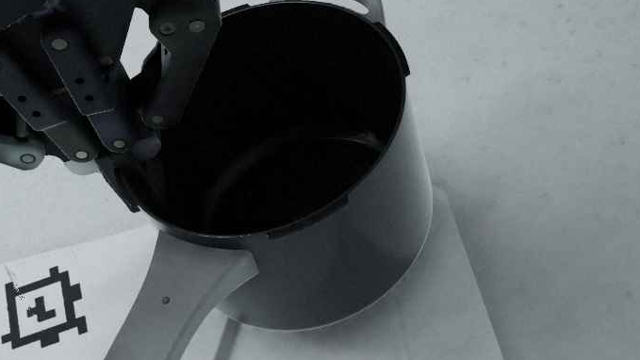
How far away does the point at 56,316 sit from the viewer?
549 mm

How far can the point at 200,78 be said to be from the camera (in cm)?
51.5

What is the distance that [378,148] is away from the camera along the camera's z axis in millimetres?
537

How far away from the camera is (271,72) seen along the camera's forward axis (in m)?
0.527

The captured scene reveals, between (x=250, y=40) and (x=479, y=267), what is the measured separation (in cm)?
13.3

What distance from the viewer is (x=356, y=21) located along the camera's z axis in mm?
484

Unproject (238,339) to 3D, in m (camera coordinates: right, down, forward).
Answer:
(-0.034, 0.066, 0.521)

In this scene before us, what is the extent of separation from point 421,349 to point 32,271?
0.610 feet

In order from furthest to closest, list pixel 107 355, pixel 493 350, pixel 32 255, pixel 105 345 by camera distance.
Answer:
pixel 32 255
pixel 105 345
pixel 493 350
pixel 107 355

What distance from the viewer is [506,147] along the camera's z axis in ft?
1.824

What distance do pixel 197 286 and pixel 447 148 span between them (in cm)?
17.2

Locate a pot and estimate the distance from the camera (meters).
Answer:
(327, 127), 0.549 meters

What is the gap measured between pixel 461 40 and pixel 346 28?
12.3 centimetres

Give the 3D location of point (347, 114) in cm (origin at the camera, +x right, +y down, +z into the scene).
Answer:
(1.2, -2.8, 54.2)

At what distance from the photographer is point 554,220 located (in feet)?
1.728

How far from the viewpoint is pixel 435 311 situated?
20.04 inches

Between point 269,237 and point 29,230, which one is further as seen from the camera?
point 29,230

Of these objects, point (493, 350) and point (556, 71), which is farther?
point (556, 71)
